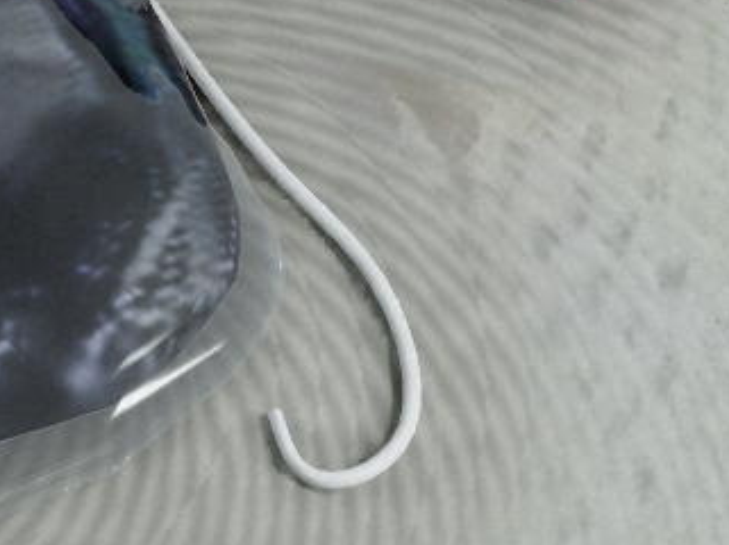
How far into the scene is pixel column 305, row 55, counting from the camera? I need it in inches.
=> ~34.1 in
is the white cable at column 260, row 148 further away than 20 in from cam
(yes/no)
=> yes
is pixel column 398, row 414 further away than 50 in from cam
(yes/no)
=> no
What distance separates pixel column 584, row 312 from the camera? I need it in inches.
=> ~32.5 in
